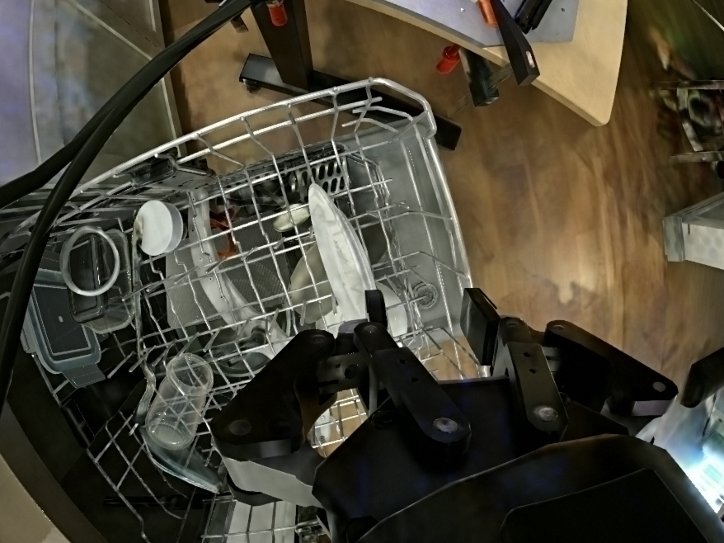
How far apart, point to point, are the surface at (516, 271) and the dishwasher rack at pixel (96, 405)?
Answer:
1207 mm
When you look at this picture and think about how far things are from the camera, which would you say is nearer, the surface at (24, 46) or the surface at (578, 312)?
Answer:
The surface at (24, 46)
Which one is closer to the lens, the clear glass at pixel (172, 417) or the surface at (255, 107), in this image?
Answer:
The clear glass at pixel (172, 417)
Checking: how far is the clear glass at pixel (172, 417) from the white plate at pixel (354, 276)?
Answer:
260 mm
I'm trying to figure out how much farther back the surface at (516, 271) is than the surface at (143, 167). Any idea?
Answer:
860 mm
